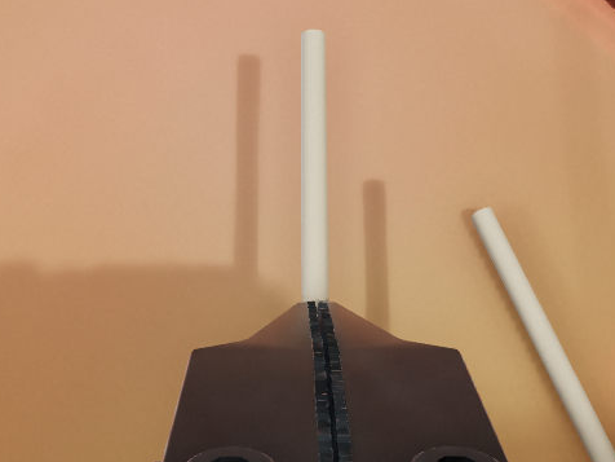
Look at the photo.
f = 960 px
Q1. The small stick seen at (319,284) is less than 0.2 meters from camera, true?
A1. yep

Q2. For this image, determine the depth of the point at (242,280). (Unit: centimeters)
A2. 17 centimeters

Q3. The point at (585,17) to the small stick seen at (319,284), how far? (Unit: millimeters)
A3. 77 millimeters

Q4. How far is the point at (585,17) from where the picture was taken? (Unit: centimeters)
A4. 17 centimeters

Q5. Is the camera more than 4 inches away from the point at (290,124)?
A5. yep

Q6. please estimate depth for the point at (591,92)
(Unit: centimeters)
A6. 17 centimeters

